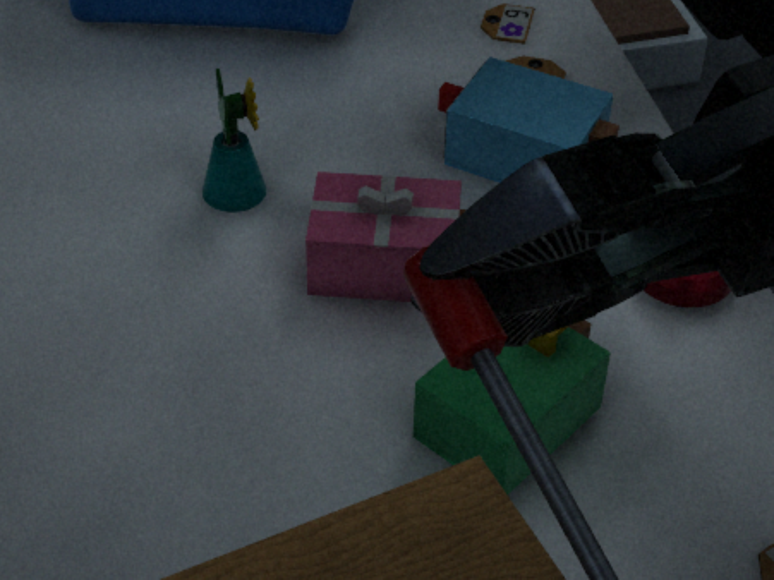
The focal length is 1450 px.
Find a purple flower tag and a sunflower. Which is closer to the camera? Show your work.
Purple flower tag: at (512, 30), depth ≈ 127.0 cm
Sunflower: at (230, 115), depth ≈ 105.9 cm
Depths: 105.9 < 127.0
Closer to the camera: sunflower
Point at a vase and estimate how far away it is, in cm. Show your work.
Position in the image: (227, 187)
Edge pixels: (206, 171), (260, 171)
Span in pixels = 260 - 206 = 54 px
True span ≈ 4.1 cm
Depth = focal length * true span / span in pixels = 1450 * 4.1 / 54 = 110.1 cm
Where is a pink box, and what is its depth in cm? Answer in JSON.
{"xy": [416, 208], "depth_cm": 102.3}
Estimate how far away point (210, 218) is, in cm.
109.7
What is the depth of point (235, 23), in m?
1.268
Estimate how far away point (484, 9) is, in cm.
130.0
